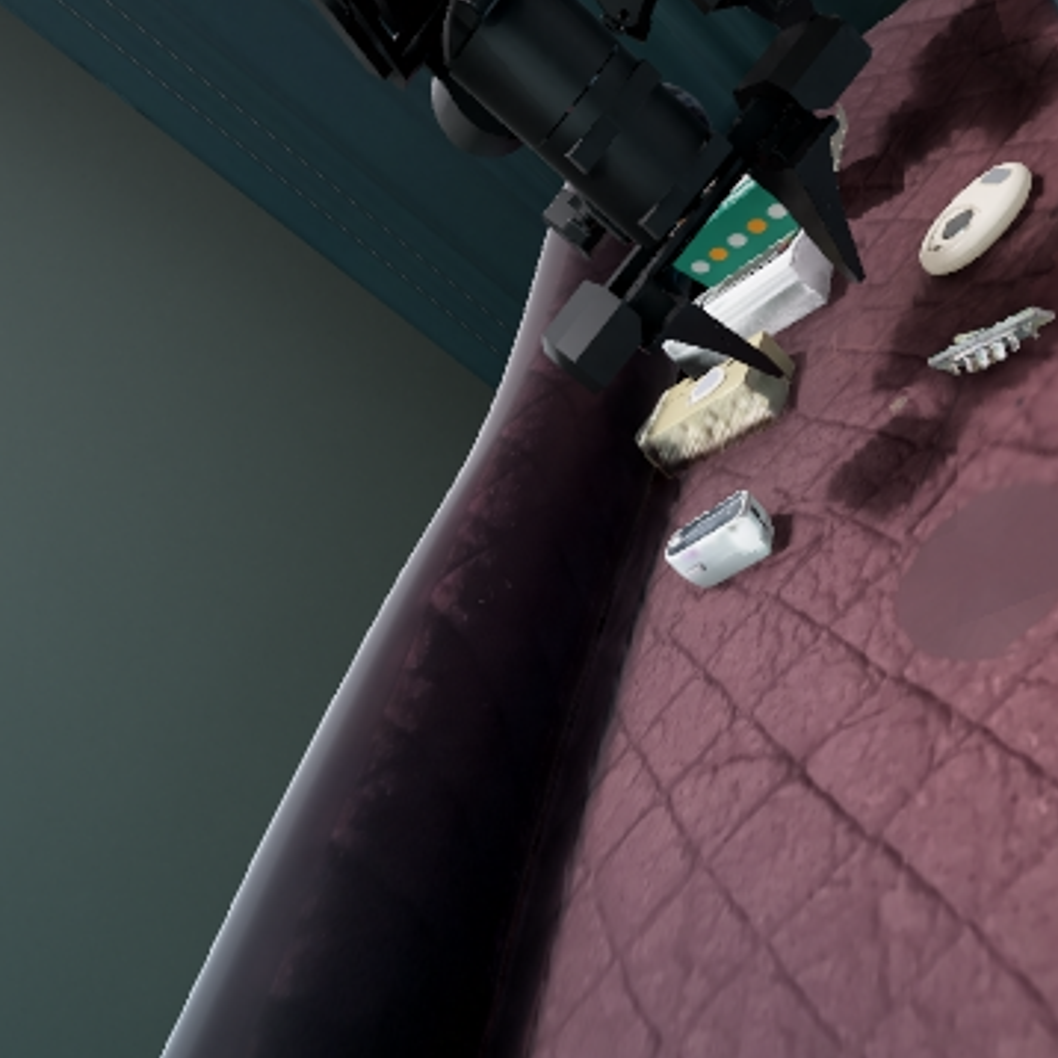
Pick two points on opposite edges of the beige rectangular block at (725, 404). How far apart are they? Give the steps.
True size ~ 11.6 cm
Edge pixels: (647, 456), (791, 362)
Size in the image = sqrt((791 - 647)**2 + (456 - 362)**2) = 172 px
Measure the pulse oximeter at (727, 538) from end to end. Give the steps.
True size ~ 5.6 cm
Edge pixels: (679, 570), (767, 514)
Size in the image = sqrt((767 - 679)**2 + (570 - 514)**2) = 104 px
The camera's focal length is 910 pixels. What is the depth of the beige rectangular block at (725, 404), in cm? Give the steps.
Distance = focal length * true size / size in the image = 910 * 11.6 / 172 = 61.4 cm
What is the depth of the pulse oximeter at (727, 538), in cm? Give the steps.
Distance = focal length * true size / size in the image = 910 * 5.6 / 104 = 49.0 cm
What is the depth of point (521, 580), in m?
0.525
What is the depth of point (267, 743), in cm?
143.9
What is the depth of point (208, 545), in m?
1.508
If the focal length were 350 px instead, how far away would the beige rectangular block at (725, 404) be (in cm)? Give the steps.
Distance = focal length * true size / size in the image = 350 * 11.6 / 172 = 23.6 cm
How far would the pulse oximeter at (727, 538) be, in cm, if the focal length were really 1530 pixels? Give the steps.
Distance = focal length * true size / size in the image = 1530 * 5.6 / 104 = 82.4 cm
